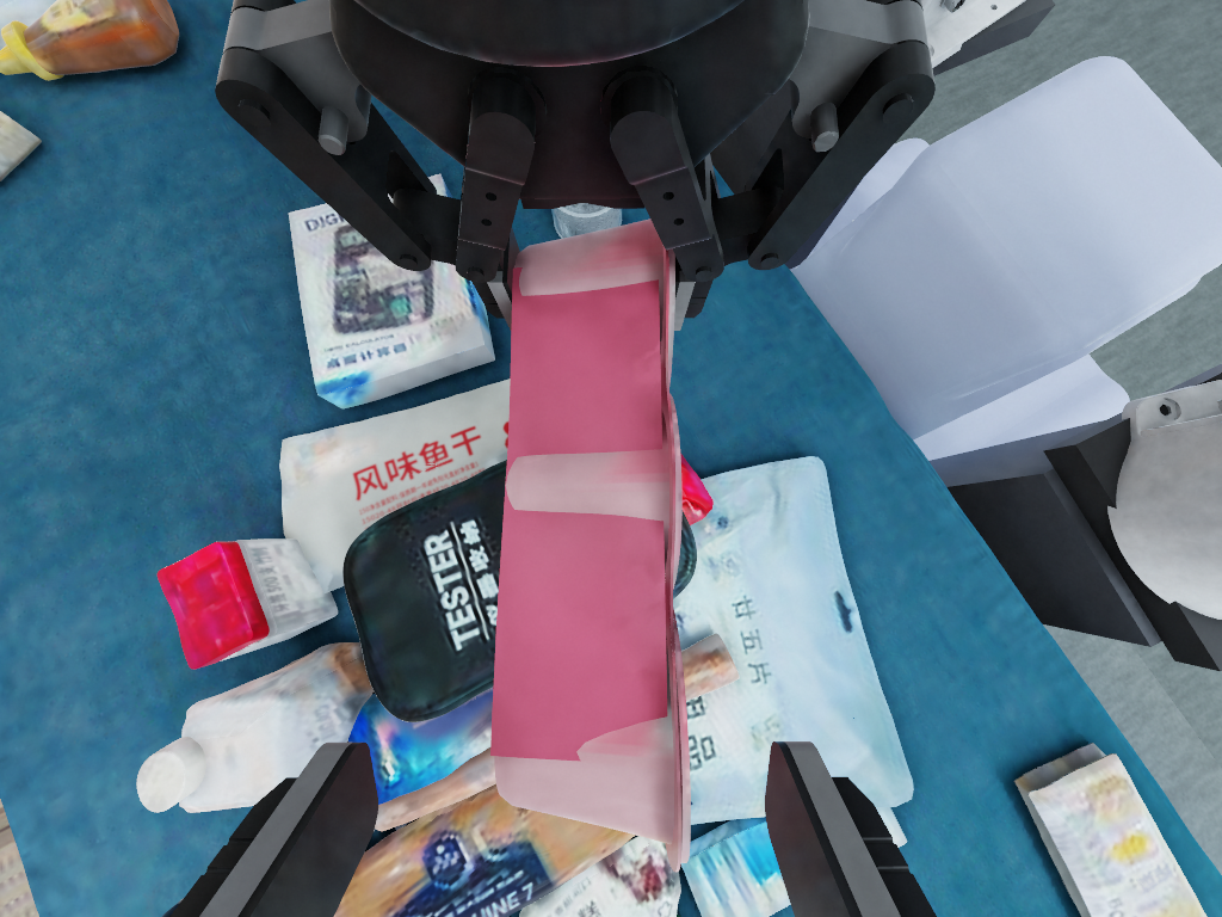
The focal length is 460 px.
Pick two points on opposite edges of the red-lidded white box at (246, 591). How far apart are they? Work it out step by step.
Real span ≈ 7.1 cm
Edges: (229, 542), (266, 646)
Span in the image = √((266 − 229)² + (646 − 542)²) = 110 px
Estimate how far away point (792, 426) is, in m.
0.359
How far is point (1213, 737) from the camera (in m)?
1.014
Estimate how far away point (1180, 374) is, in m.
1.149
